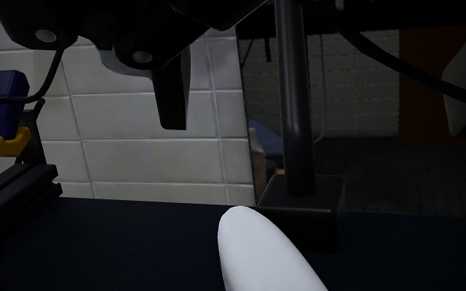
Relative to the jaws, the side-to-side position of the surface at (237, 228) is 16 millimeters to the left.
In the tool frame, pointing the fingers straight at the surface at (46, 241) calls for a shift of 146 millimeters to the left and 13 millimeters up.
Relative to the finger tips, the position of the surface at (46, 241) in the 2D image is lower.
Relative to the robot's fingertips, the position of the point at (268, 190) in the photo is lower.
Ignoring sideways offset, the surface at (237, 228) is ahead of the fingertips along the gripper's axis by 144 millimeters.
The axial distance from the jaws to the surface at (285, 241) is 131 millimeters.
